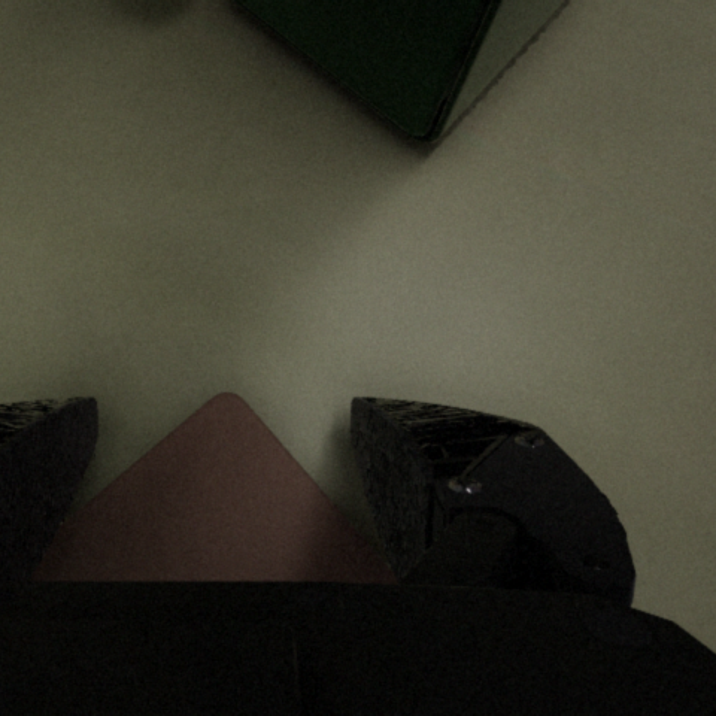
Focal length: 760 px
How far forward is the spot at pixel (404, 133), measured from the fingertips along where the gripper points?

41 millimetres

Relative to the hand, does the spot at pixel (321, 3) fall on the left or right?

right

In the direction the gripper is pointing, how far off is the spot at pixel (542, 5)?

24 millimetres

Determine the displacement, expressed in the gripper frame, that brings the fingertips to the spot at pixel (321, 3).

right 24 millimetres, up 99 millimetres and forward 29 millimetres

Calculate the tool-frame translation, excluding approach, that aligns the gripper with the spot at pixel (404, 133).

right 49 millimetres and up 68 millimetres

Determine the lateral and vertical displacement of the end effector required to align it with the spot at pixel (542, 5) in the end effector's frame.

right 79 millimetres and up 98 millimetres

